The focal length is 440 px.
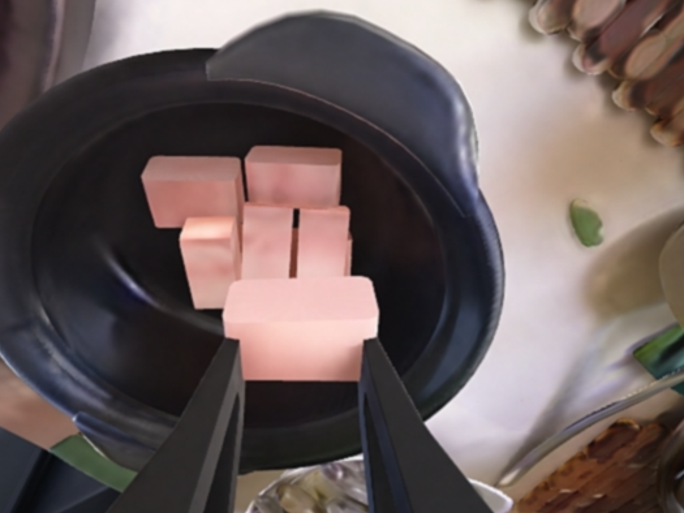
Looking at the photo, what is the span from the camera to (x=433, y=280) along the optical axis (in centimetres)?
18.2

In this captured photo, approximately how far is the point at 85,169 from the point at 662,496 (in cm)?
48.8

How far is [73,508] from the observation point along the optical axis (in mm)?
797

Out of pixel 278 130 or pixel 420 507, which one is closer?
pixel 420 507

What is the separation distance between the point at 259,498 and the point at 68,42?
0.28m

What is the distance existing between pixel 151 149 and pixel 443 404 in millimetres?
163

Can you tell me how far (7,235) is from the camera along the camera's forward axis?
0.435 feet

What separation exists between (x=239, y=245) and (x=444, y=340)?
96mm

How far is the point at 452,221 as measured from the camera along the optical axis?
142 mm

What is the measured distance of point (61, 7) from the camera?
0.13m

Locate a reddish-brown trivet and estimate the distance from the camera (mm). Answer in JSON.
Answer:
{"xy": [623, 492], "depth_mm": 403}

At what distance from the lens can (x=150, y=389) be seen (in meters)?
0.20

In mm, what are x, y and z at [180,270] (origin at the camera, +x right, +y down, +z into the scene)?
(-86, 7, 223)

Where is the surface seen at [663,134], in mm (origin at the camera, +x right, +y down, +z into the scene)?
(140, -54, 203)

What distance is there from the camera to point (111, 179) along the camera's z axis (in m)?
0.18

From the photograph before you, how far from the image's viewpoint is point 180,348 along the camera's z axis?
224mm

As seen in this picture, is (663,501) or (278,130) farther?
(663,501)

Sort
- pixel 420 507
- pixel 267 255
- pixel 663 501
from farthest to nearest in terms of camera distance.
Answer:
pixel 663 501, pixel 267 255, pixel 420 507
